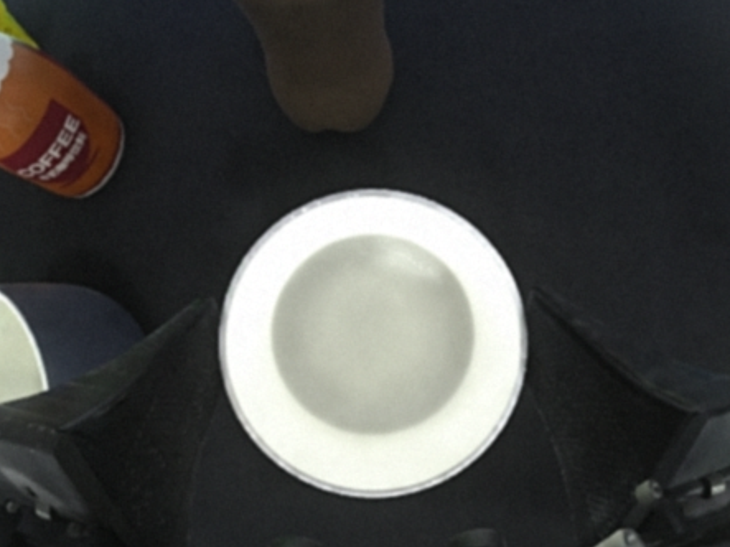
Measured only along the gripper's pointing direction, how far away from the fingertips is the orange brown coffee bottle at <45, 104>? 6.9 cm
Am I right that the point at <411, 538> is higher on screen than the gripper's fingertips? no
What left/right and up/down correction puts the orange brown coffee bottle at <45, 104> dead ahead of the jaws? left 14.5 cm, then up 6.3 cm
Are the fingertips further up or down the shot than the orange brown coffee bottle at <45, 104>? down
